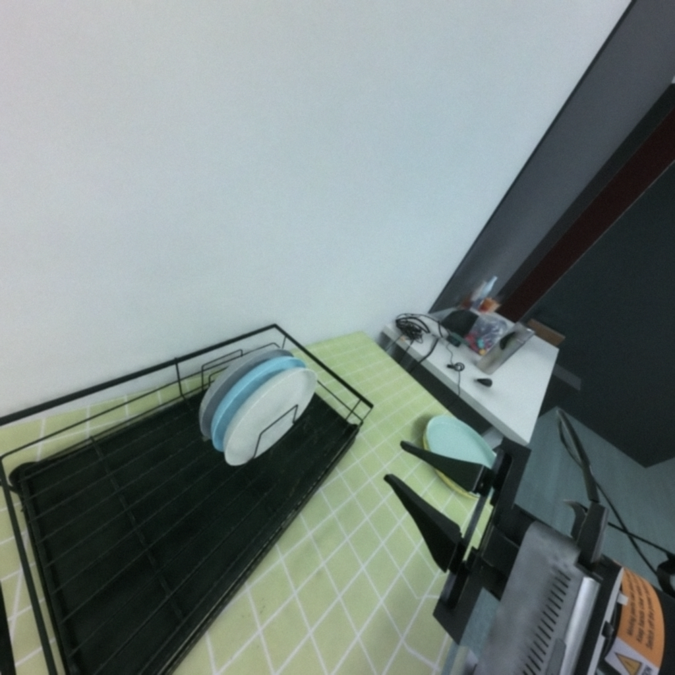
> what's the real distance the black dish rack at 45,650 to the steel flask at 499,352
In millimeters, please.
~1092 mm.
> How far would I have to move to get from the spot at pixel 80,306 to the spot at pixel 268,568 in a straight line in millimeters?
~437 mm.
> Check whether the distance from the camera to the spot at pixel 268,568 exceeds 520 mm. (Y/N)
N.
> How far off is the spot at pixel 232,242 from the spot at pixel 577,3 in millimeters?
~949 mm.
